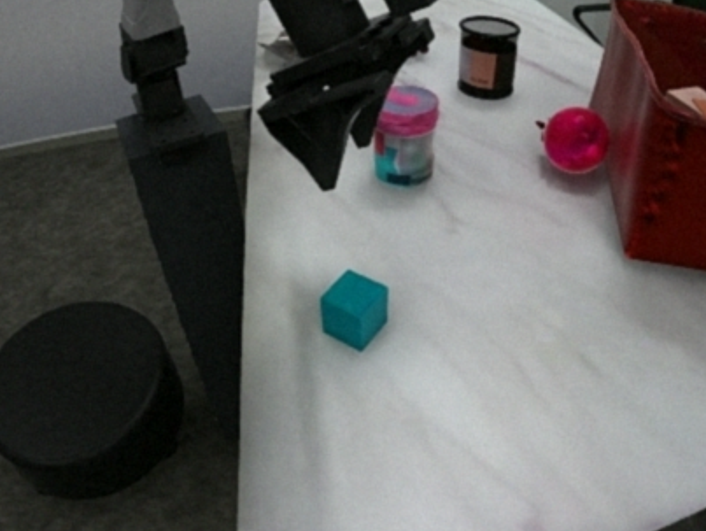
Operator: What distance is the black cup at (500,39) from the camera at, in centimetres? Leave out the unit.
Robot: 71.4
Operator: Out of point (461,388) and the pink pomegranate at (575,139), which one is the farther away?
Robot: pink pomegranate at (575,139)
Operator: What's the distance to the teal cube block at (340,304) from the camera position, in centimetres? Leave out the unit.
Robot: 43.6
